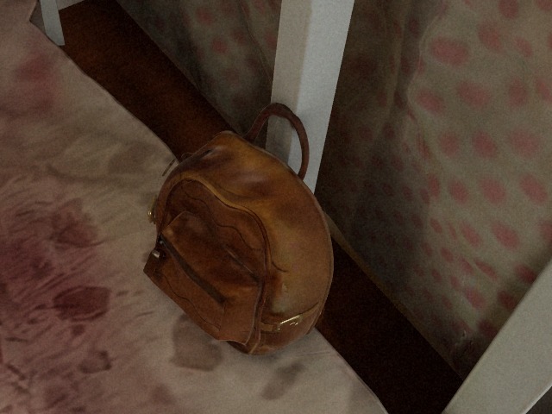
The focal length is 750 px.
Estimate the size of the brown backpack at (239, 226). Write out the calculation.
True size: about 22.6 cm
Edge pixels: (197, 151), (300, 337)
Size in the image = sqrt((300 - 197)^2 + (337 - 151)^2) = 213 px
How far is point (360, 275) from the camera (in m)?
1.251
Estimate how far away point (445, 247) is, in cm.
79.8
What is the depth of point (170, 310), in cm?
85.1
